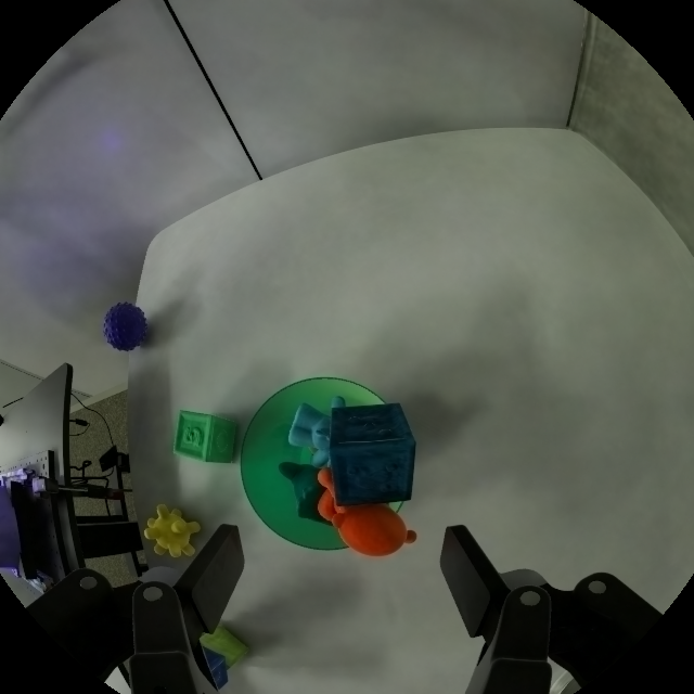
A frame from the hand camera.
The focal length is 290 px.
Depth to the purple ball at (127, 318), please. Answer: 37 cm
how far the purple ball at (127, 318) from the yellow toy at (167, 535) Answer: 33 cm
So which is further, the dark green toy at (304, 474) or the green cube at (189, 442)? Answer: The green cube
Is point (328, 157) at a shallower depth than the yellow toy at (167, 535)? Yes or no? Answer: No
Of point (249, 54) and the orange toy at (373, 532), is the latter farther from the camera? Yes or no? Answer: No
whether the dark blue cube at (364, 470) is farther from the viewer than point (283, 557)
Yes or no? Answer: No
